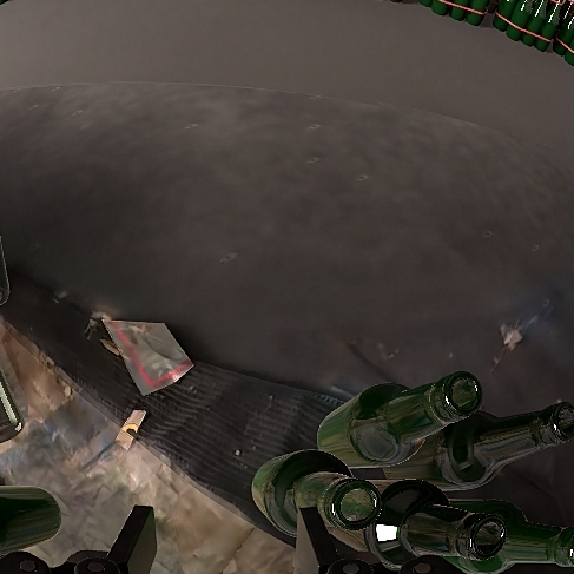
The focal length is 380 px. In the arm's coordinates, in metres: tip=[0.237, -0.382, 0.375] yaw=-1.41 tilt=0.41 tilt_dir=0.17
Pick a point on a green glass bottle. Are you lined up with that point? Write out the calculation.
Green glass bottle: at (367, 421)
Going straight down, the gripper lands at: (233, 487)
Offset right in the image ~ 0.102 m
Offset up in the image ~ 0.052 m
Image right, in the arm's axes = (cos(yaw), sin(yaw)) = (cos(-1.41), sin(-1.41)) = (0.160, -0.987)
Image up, in the arm's axes = (-sin(yaw), cos(yaw)) = (0.987, 0.160)
Move = offset right * image right + offset up * image up = 0.102 * (0.160, -0.987) + 0.052 * (0.987, 0.160) = (0.068, -0.092) m
Goal = tip + move = (0.237, -0.382) + (0.068, -0.092) = (0.305, -0.474) m
Length of the move = sqrt(0.068**2 + (-0.092)**2) = 0.114 m
Lined up (within 0.02 m)? 0.114 >= 0.02, so no
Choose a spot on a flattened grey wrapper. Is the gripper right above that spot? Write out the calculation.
Flattened grey wrapper: at (153, 342)
Going straight down, the gripper lands at: (233, 487)
Offset right in the image ~ -0.097 m
Offset up in the image ~ 0.169 m
Image right, in the arm's axes = (cos(yaw), sin(yaw)) = (cos(-1.41), sin(-1.41)) = (0.160, -0.987)
Image up, in the arm's axes = (-sin(yaw), cos(yaw)) = (0.987, 0.160)
Move = offset right * image right + offset up * image up = -0.097 * (0.160, -0.987) + 0.169 * (0.987, 0.160) = (0.151, 0.123) m
Goal = tip + move = (0.237, -0.382) + (0.151, 0.123) = (0.388, -0.259) m
Length of the move = sqrt(0.151**2 + 0.123**2) = 0.195 m
Lined up (within 0.02 m)? 0.195 >= 0.02, so no
